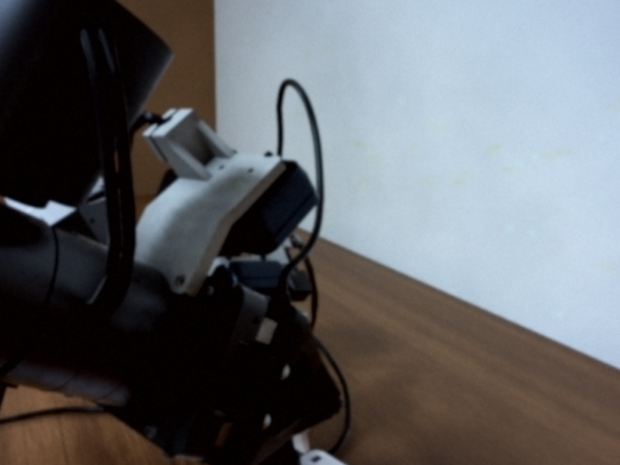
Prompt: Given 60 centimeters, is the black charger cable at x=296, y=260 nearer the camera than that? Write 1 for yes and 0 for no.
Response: 1

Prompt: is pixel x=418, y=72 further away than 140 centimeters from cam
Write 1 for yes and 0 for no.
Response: 0

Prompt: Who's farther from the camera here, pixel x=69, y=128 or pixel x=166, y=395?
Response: pixel x=166, y=395

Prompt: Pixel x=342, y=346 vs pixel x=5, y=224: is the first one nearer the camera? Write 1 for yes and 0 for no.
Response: 0

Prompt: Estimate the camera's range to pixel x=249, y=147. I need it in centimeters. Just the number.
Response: 131.5

